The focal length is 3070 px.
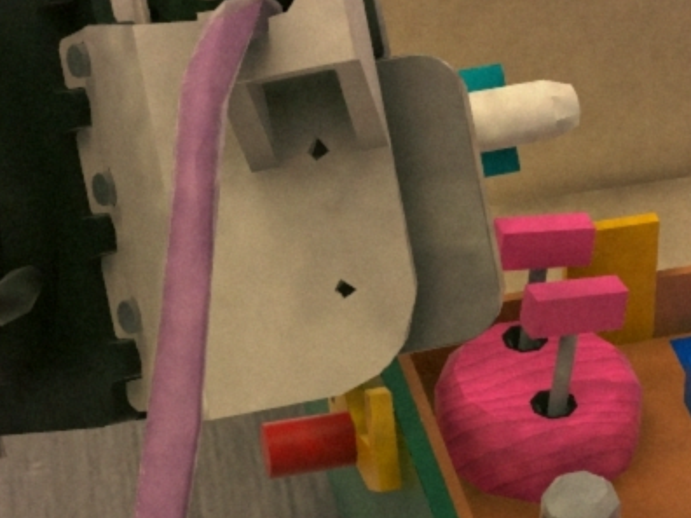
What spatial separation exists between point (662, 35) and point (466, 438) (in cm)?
20.6

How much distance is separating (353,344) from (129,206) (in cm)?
4.8

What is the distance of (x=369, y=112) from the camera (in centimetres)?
42.1

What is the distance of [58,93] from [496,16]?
363 mm

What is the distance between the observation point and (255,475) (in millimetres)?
786

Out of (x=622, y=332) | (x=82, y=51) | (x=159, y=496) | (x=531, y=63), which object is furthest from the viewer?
(x=531, y=63)

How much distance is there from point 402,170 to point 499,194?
1.418 ft

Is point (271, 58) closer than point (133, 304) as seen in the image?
Yes

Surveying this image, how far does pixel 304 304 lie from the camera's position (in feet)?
1.416

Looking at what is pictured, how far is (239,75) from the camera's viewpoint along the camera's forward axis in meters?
0.406

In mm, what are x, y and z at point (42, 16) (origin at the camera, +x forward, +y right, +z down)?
(482, -47, -38)

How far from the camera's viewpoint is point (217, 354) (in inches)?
17.07

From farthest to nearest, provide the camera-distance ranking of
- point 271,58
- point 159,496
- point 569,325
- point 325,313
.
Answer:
point 569,325 → point 325,313 → point 271,58 → point 159,496

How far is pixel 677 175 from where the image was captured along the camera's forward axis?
87.7 cm

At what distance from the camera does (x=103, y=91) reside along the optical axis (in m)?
0.462

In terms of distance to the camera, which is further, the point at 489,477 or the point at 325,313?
the point at 489,477

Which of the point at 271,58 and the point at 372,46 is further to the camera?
the point at 372,46

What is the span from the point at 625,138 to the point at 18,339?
0.398 metres

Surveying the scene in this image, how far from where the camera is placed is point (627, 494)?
68.0cm

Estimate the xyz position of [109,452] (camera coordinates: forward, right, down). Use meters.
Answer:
(0.794, -0.061, 0.050)

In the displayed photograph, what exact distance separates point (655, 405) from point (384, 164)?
0.941 ft

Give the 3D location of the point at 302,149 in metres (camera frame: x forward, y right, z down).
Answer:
(0.431, -0.006, -0.015)

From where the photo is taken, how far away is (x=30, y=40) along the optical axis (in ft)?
1.588
